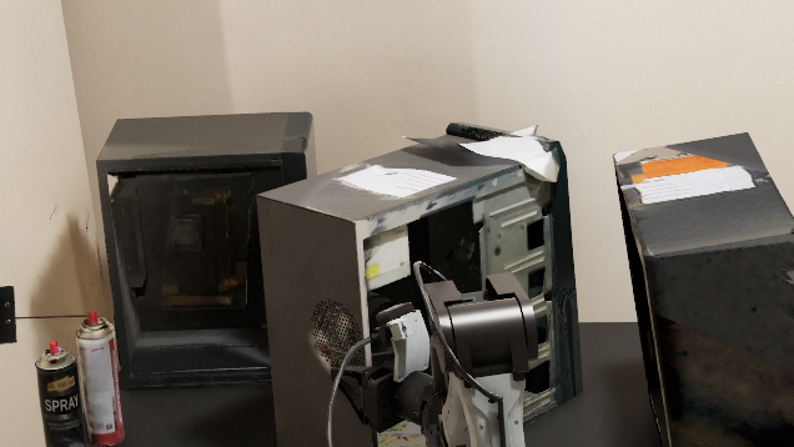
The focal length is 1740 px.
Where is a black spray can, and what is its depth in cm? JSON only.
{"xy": [54, 372], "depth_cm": 218.6}
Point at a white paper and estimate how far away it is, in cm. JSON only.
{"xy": [551, 165], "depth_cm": 220.1}
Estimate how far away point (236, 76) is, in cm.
260.9
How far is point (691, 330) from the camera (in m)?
1.870
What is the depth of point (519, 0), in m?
2.436
